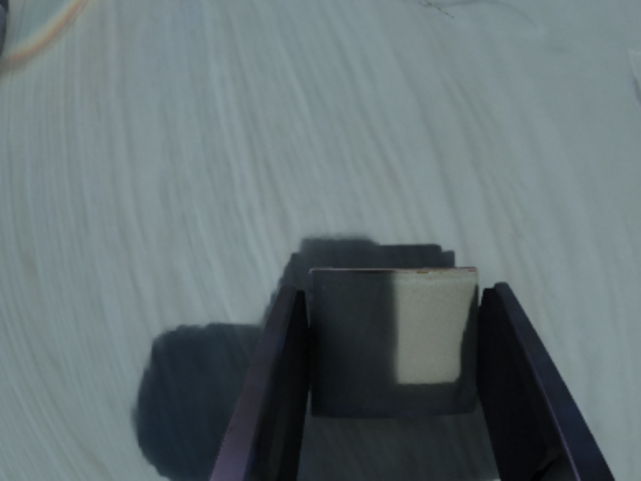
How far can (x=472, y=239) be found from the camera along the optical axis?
13.9 centimetres

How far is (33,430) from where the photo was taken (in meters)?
0.146

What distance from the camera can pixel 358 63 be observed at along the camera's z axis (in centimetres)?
14.4

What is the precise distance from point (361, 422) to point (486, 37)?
175 millimetres

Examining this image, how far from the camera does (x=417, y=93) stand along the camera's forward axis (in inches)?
5.62

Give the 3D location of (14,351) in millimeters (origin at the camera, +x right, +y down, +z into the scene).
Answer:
(-161, 63, 148)

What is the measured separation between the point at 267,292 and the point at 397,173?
0.222 ft

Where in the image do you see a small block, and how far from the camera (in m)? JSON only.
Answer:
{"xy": [422, 350], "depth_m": 0.101}

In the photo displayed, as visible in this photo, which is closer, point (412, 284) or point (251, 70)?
point (412, 284)

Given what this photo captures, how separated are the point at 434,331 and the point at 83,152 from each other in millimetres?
164

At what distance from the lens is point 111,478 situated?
5.64 inches

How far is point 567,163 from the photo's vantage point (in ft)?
0.452

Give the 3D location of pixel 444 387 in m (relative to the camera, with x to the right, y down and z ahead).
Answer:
(0.034, 0.043, 0.100)

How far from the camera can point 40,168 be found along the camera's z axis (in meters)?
0.151

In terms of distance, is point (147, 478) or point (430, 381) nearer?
point (430, 381)

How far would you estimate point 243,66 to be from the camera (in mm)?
147

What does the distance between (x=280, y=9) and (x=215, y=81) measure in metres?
0.045
